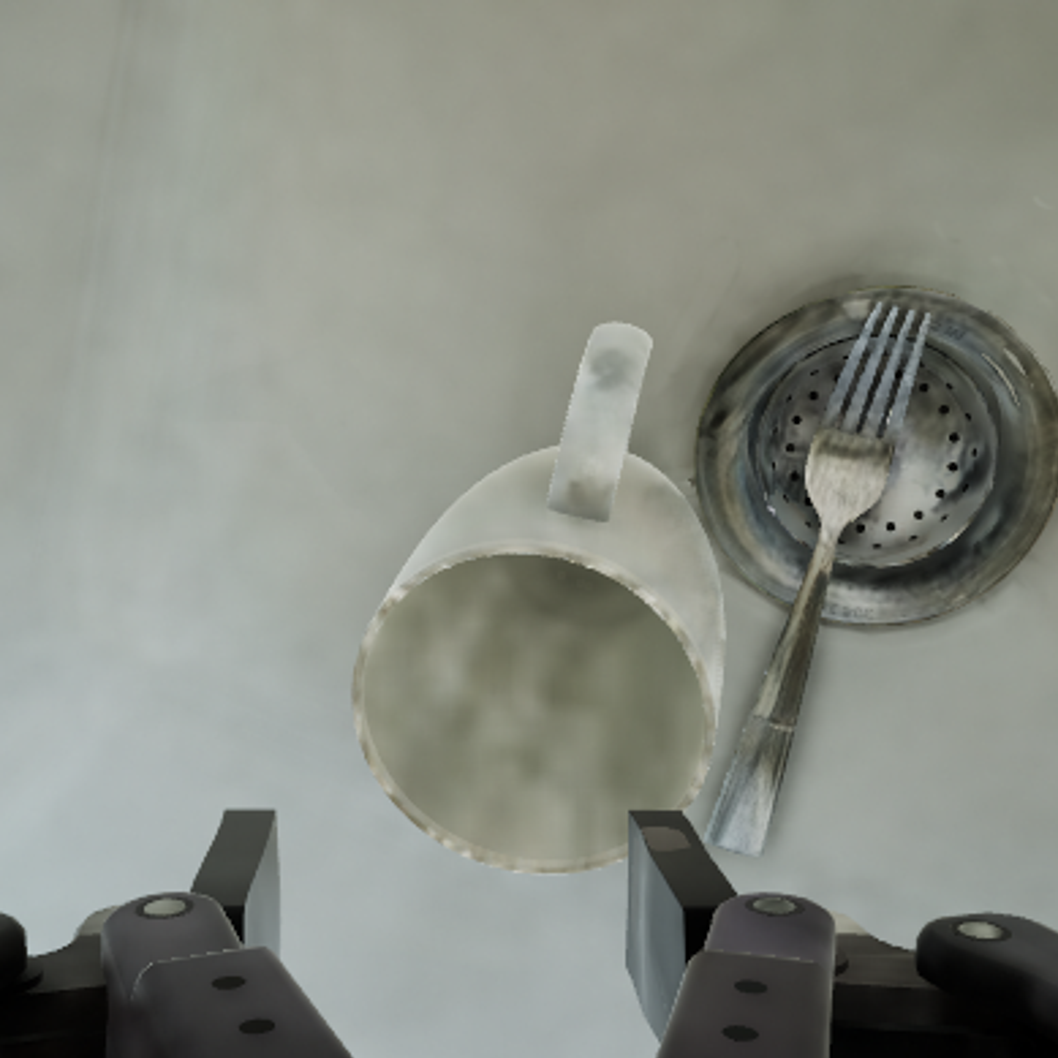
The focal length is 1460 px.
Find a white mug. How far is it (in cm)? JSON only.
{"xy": [507, 605], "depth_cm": 49.9}
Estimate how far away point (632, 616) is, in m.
0.501
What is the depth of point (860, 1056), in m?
0.138
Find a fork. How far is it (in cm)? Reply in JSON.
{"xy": [836, 496], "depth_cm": 49.3}
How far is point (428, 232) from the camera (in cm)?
48.3
